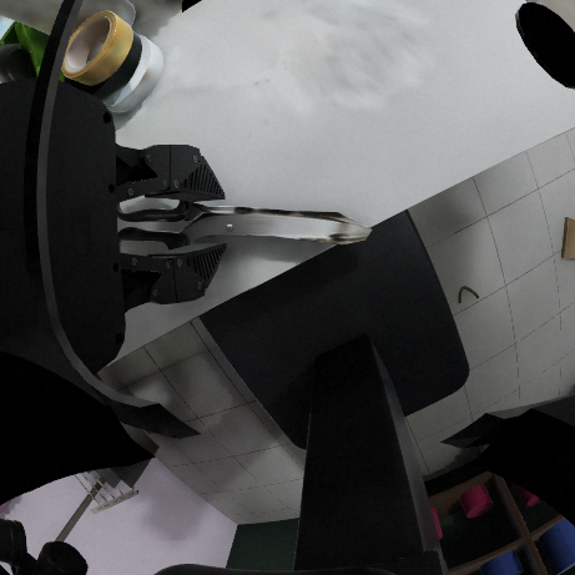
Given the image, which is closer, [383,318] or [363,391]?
[363,391]

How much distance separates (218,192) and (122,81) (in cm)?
14.8

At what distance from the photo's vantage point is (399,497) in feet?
0.801

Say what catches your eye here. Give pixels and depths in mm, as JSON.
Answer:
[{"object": "white roll", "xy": [151, 60], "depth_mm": 176}, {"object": "gold roll", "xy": [72, 64], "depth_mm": 140}, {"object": "black handled scissors", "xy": [221, 222], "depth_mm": 202}]

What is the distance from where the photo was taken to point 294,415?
0.760m

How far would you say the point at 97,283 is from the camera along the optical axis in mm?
70

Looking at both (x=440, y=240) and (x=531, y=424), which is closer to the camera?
(x=531, y=424)

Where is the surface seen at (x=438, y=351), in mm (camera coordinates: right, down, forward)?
(385, 166, 651)

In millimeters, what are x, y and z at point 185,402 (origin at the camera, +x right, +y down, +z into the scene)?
(-489, 545, 1231)

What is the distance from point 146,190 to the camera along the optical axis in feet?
0.361

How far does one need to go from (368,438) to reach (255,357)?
412mm

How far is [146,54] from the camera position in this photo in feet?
0.565

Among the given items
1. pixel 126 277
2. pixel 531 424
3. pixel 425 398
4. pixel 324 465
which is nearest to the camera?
pixel 531 424

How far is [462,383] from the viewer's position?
669mm

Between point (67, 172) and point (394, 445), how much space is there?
0.412m

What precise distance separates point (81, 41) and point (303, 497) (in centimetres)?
56.4

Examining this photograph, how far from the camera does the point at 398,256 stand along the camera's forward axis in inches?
23.71

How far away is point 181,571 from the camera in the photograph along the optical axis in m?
0.105
